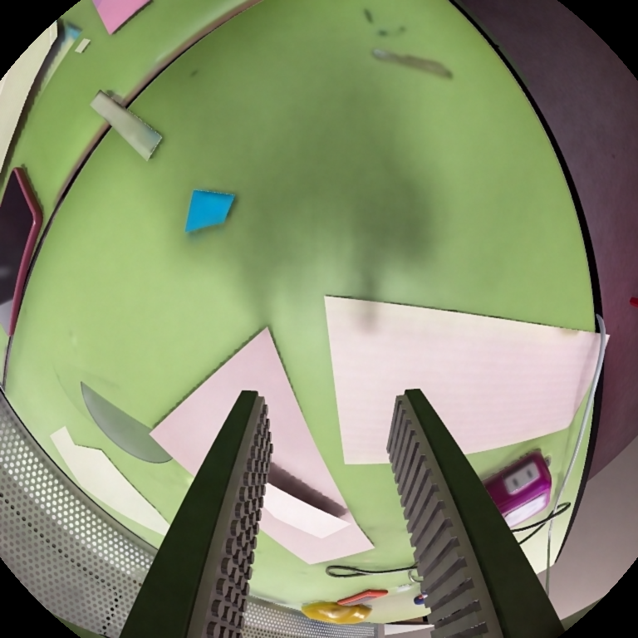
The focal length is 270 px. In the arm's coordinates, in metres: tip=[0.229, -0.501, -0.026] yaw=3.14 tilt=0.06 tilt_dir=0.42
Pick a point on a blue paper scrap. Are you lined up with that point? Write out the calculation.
Blue paper scrap: pixel (216, 209)
Where the gripper would land: (333, 349)
Error right in the picture ~ -0.049 m
Error up in the picture ~ 0.063 m
Picture right, in the arm's axes = (cos(yaw), sin(yaw)) = (cos(3.14), sin(3.14)) = (-1.000, 0.002)
Picture up, in the arm's axes = (-sin(yaw), cos(yaw)) = (-0.002, -1.000)
Move = error right * picture right + error up * picture up = -0.049 * (-1.000, 0.002) + 0.063 * (-0.002, -1.000) = (0.049, -0.063) m
New position = tip + move = (0.229, -0.501) + (0.049, -0.063) = (0.278, -0.564) m
Distance to move = sqrt(0.049**2 + (-0.063)**2) = 0.080 m
Lined up (within 0.02 m)? 0.080 >= 0.02, so no
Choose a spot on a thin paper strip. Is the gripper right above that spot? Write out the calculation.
Thin paper strip: pixel (148, 137)
Where the gripper would land: (333, 349)
Error right in the picture ~ -0.087 m
Error up in the picture ~ 0.104 m
Picture right, in the arm's axes = (cos(yaw), sin(yaw)) = (cos(3.14), sin(3.14)) = (-1.000, 0.002)
Picture up, in the arm's axes = (-sin(yaw), cos(yaw)) = (-0.002, -1.000)
Move = error right * picture right + error up * picture up = -0.087 * (-1.000, 0.002) + 0.104 * (-0.002, -1.000) = (0.087, -0.104) m
New position = tip + move = (0.229, -0.501) + (0.087, -0.104) = (0.316, -0.605) m
Distance to move = sqrt(0.087**2 + (-0.104)**2) = 0.136 m
Lined up (within 0.02 m)? 0.136 >= 0.02, so no
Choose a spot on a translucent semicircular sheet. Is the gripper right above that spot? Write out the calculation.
Translucent semicircular sheet: pixel (132, 434)
Where the gripper would land: (333, 349)
Error right in the picture ~ -0.151 m
Error up in the picture ~ -0.083 m
Picture right, in the arm's axes = (cos(yaw), sin(yaw)) = (cos(3.14), sin(3.14)) = (-1.000, 0.002)
Picture up, in the arm's axes = (-sin(yaw), cos(yaw)) = (-0.002, -1.000)
Move = error right * picture right + error up * picture up = -0.151 * (-1.000, 0.002) + (-0.083) * (-0.002, -1.000) = (0.151, 0.083) m
New position = tip + move = (0.229, -0.501) + (0.151, 0.083) = (0.380, -0.418) m
Distance to move = sqrt(0.151**2 + 0.083**2) = 0.172 m
Lined up (within 0.02 m)? 0.172 >= 0.02, so no
